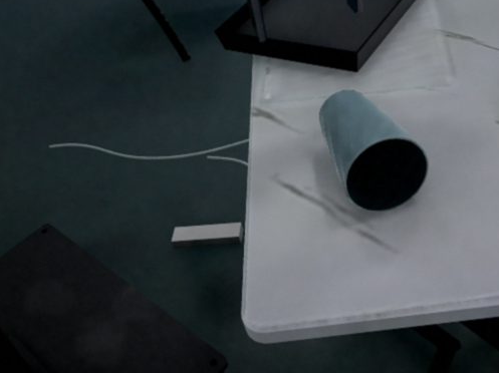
- How wide is the cup, for grasping purposes, in centimetres? Leave out the unit.
= 7.7
- Find the depth of the cup. (in centimetres) Leave out the unit.
= 66.3
- Depth reading at the white power strip, in centimetres? Leave out the unit.
= 161.0
